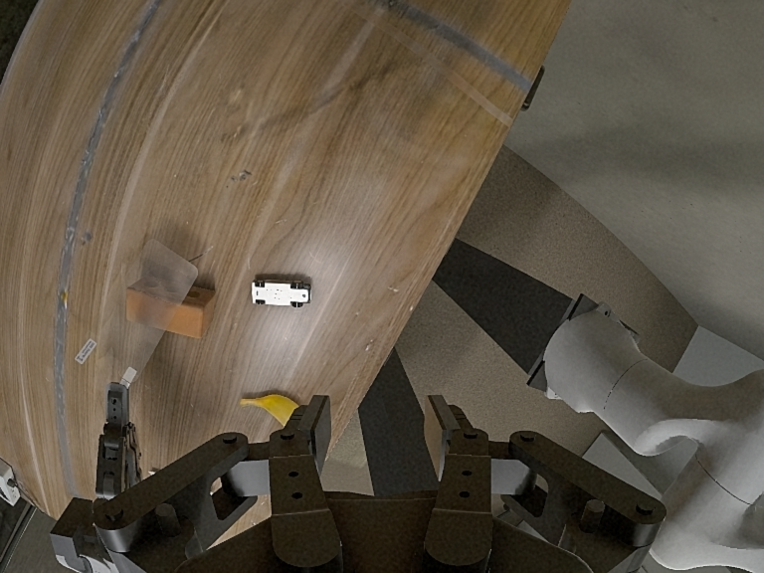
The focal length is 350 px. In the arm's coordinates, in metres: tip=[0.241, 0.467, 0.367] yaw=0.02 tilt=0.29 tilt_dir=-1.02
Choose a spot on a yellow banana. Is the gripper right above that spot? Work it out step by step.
Yellow banana: pixel (275, 402)
Where the gripper would land: (340, 262)
Error right in the image ≈ -0.097 m
Error up in the image ≈ -0.177 m
Image right, in the arm's axes = (cos(yaw), sin(yaw)) = (cos(0.02), sin(0.02)) = (1.000, 0.020)
Image up, in the arm's axes = (-sin(yaw), cos(yaw)) = (-0.020, 1.000)
Move = error right * image right + error up * image up = -0.097 * (1.000, 0.020) + (-0.177) * (-0.020, 1.000) = (-0.093, -0.179) m
New position = tip + move = (0.241, 0.467) + (-0.093, -0.179) = (0.148, 0.288) m
Length of the move = sqrt((-0.093)^2 + (-0.179)^2) = 0.202 m
Lined up (within 0.02 m)? 0.202 >= 0.02, so no
